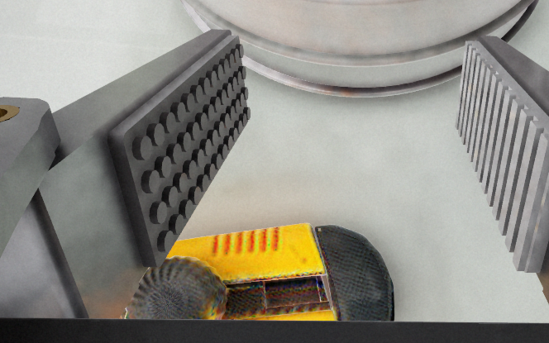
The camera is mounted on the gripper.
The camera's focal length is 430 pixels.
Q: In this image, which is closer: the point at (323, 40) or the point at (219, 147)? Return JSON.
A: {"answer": "point at (219, 147)"}
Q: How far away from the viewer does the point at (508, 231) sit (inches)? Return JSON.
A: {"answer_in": 2.5}
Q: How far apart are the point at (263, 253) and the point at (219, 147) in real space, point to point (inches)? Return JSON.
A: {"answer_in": 1.8}
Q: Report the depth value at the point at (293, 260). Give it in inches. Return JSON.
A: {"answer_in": 5.0}
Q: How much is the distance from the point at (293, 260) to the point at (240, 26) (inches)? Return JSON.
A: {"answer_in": 2.8}
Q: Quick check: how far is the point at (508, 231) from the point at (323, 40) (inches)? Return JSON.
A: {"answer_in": 3.1}
